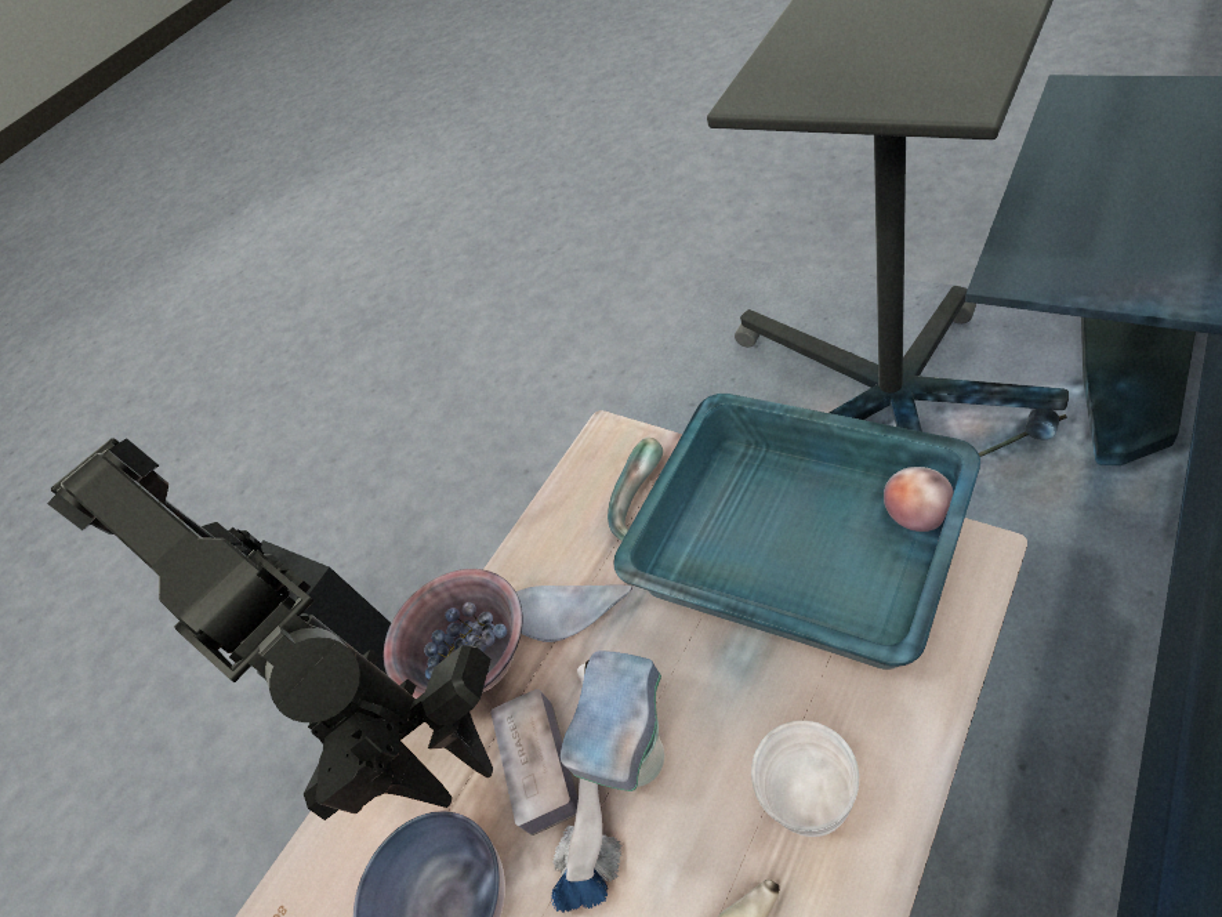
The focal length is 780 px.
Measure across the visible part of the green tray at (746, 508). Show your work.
True size ≈ 33.8 cm
Edge pixels: (661, 472), (951, 564)
Size in the image = √((951 - 661)² + (564 - 472)²) = 304 px
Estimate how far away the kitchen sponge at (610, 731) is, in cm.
69.8
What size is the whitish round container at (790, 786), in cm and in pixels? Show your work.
True size ≈ 9.5 cm
Edge pixels: (758, 744), (851, 807)
Size in the image = √((851 - 758)² + (807 - 744)²) = 112 px
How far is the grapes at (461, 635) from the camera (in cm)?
86.9
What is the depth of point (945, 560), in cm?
78.8
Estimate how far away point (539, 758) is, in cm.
79.4
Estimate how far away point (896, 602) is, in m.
0.85
